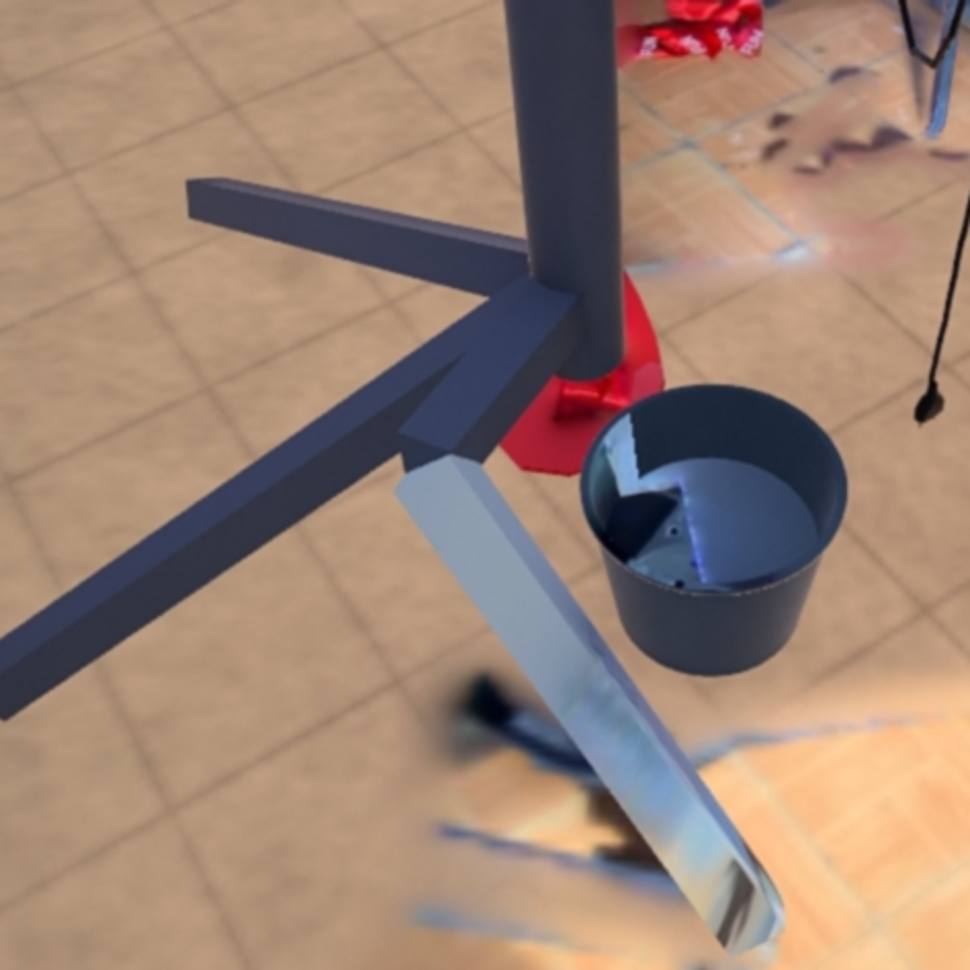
| width across the dark blue bucket at column 737, row 486 | 28 centimetres |
| the black cord at column 930, row 400 or the dark blue bucket at column 737, row 486 farther away | The dark blue bucket |
